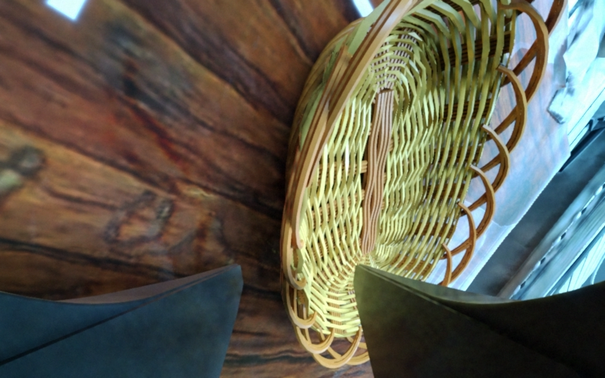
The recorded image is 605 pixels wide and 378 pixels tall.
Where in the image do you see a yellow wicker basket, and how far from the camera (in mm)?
(322, 107), 73 mm

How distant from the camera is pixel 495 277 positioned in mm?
408

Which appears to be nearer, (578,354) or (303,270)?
(578,354)

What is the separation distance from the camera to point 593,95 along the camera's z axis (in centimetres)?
33.7

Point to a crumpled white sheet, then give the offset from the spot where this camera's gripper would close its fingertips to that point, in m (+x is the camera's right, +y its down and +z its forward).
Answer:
[565,107], offset (0.266, -0.116, 0.170)

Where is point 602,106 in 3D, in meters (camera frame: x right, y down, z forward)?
(0.387, -0.107, 0.365)

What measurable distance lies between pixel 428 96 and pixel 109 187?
0.147 meters

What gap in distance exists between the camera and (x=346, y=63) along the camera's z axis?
0.075 meters

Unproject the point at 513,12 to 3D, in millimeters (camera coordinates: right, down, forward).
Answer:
(81, -68, 109)

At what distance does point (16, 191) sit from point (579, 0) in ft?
1.173

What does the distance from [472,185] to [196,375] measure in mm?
268

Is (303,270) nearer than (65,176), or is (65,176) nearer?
(65,176)

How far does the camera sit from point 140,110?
0.291 feet

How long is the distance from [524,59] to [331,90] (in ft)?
0.365

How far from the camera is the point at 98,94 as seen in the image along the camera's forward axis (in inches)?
3.19

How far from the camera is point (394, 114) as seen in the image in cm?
13.9

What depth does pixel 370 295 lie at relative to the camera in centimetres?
8.8

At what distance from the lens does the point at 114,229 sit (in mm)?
101

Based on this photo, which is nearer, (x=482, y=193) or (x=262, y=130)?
(x=262, y=130)
